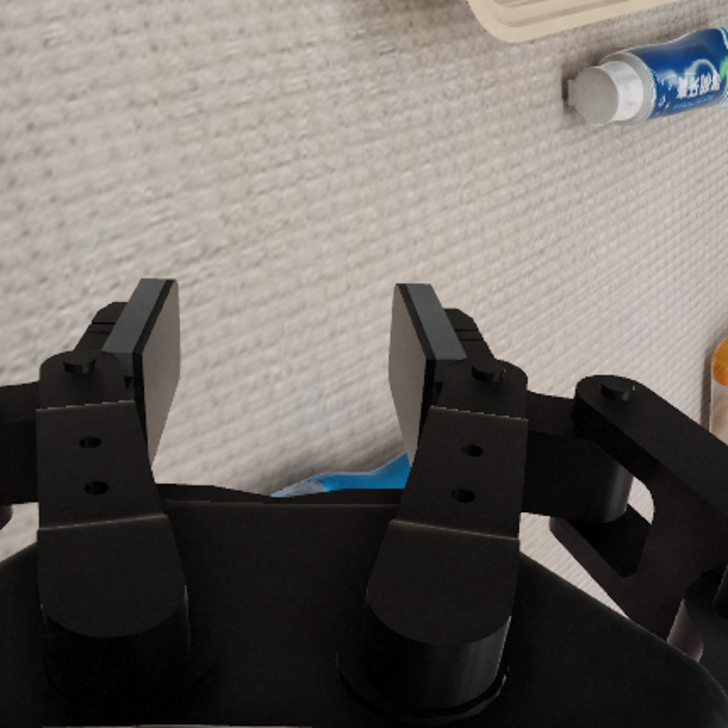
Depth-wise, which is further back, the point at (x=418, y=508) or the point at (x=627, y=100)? The point at (x=627, y=100).
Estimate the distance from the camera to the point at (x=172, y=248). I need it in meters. ~0.263 m.
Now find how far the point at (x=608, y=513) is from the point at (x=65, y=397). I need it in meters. ~0.079 m.
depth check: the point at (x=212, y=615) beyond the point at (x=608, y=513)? No.
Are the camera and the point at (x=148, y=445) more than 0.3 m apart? No.
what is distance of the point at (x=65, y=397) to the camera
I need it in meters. ~0.104 m.
